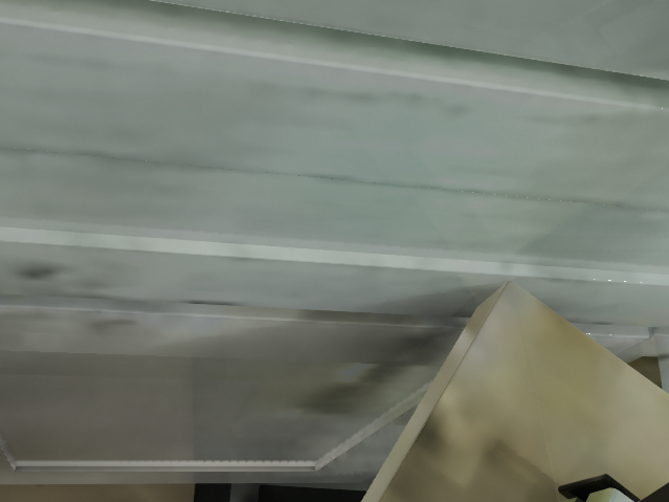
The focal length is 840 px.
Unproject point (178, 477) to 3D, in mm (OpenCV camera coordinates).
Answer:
(-149, 217, 822)

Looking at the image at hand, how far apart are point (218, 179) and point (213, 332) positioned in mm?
143

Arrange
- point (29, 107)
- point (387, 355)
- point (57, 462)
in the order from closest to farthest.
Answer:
point (29, 107)
point (387, 355)
point (57, 462)

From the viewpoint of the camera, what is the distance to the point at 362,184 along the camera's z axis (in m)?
0.271

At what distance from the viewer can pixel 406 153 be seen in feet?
0.794

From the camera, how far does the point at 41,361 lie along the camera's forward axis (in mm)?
447

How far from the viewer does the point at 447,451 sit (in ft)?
1.004

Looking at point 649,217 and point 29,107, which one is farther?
point 649,217

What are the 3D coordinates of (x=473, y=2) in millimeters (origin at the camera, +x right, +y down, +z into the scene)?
(28, -51, 168)

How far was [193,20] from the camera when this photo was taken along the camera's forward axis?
19.6 centimetres

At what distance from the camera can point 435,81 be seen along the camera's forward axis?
0.682 ft

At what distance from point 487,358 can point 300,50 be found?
0.168m

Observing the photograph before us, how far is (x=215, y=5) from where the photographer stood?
0.552 ft

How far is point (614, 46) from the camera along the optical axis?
182 mm

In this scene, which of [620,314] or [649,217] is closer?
[649,217]

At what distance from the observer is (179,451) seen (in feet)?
2.345

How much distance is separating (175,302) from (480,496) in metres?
0.147

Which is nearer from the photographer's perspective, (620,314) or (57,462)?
(620,314)

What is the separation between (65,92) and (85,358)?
0.859 feet

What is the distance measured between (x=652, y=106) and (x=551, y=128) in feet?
0.090

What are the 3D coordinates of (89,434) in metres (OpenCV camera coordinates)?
(-0.181, 0.135, 0.634)

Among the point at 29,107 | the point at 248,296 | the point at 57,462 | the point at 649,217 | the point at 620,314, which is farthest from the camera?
the point at 57,462

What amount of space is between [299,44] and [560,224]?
14.4cm
